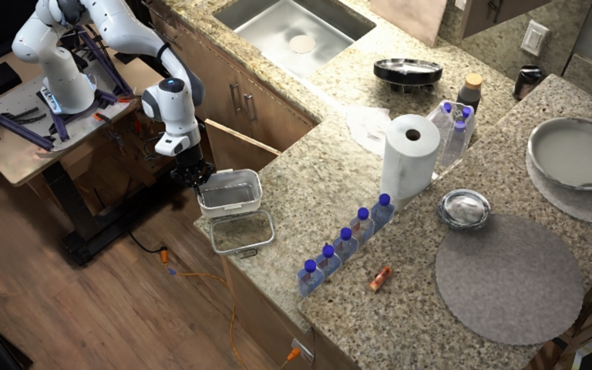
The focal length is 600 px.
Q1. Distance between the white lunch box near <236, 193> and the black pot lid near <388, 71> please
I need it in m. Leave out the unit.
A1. 0.65

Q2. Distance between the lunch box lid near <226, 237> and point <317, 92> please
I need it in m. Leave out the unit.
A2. 0.66

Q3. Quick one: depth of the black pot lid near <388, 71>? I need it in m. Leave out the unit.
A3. 1.98

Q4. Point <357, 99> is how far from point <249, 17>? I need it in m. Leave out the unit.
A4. 0.75

